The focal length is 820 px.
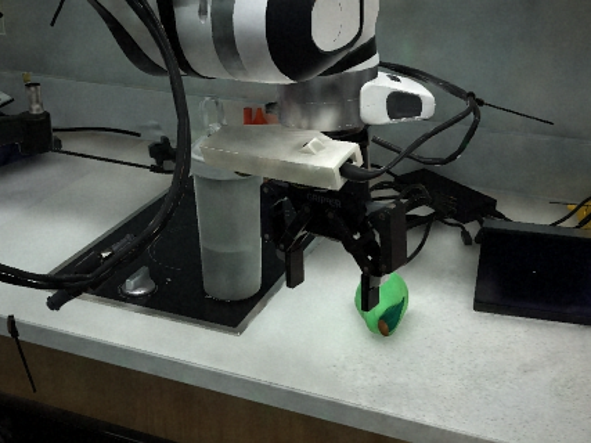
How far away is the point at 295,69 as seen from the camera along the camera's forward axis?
1.888 feet

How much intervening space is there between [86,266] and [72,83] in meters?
1.172

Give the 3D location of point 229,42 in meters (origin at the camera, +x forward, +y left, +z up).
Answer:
(0.571, 0.046, 0.124)

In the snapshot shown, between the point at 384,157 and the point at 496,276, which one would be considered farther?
the point at 384,157

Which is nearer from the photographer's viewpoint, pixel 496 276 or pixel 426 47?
pixel 496 276

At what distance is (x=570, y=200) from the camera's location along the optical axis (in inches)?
51.42

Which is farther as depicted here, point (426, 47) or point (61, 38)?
point (61, 38)

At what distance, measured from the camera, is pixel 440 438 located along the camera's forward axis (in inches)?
32.36

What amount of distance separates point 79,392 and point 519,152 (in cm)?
75.7

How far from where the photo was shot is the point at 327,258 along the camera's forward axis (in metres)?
1.140

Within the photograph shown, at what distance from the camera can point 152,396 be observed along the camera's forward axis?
0.989 metres

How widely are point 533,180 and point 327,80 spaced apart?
2.477 ft

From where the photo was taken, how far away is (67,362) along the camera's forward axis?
102.3cm

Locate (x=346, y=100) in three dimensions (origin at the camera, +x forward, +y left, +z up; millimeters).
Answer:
(661, -41, 97)

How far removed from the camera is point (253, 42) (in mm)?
562

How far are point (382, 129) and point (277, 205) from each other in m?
0.633

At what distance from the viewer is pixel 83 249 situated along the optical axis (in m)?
1.154
